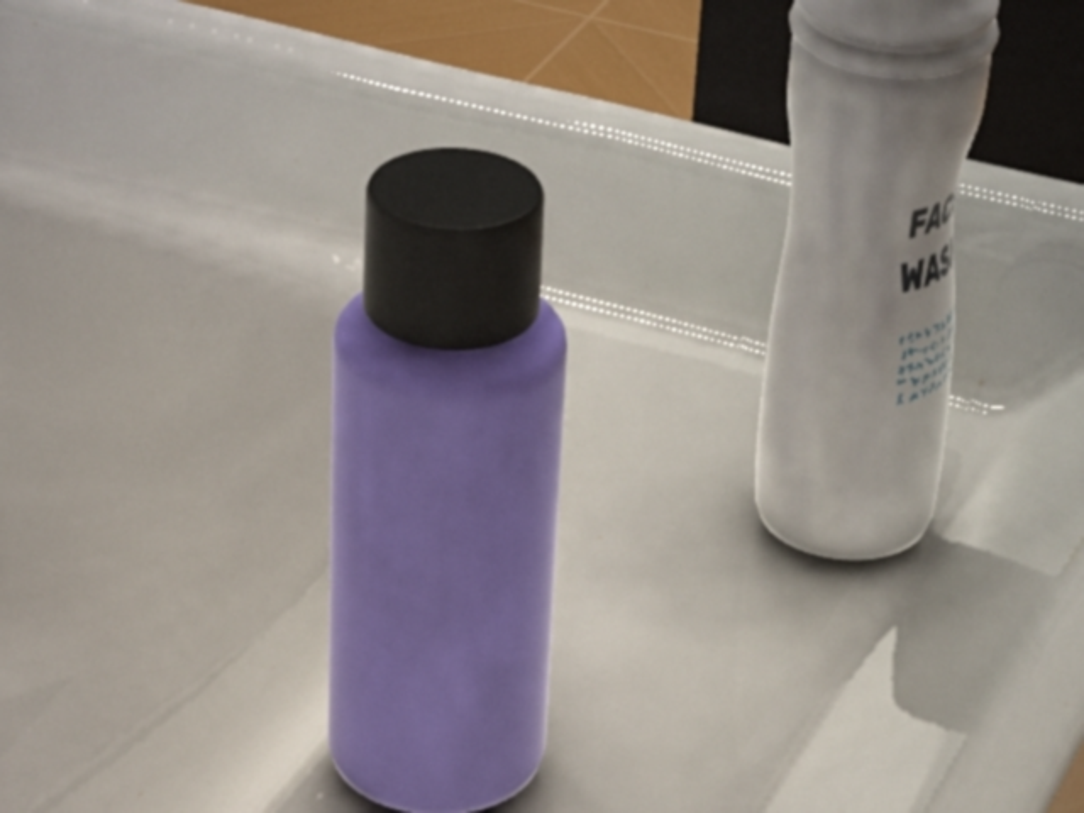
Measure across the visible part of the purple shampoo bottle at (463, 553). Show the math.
Physical size: about 4.0 cm
Edges: (330, 550), (555, 556)
Size in pixels = sqrt((555 - 330)^2 + (556 - 550)^2) = 225 px
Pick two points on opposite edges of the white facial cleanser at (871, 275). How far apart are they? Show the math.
Physical size: about 3.5 cm
Edges: (779, 268), (955, 282)
Size in pixels = sqrt((955 - 779)^2 + (282 - 268)^2) = 177 px
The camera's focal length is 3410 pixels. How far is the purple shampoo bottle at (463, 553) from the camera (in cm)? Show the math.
Distance from the camera = focal length * physical size / size in pixels = 3410 * 4.0 / 225 = 60.6 cm
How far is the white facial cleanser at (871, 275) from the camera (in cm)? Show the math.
Distance from the camera = focal length * physical size / size in pixels = 3410 * 3.5 / 177 = 67.4 cm
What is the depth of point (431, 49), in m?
2.569
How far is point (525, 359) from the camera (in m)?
0.577
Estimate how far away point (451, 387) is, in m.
0.572
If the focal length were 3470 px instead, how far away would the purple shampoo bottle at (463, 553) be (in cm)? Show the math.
Distance from the camera = focal length * physical size / size in pixels = 3470 * 4.0 / 225 = 61.7 cm
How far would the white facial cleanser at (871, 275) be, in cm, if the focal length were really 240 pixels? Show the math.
Distance from the camera = focal length * physical size / size in pixels = 240 * 3.5 / 177 = 4.7 cm
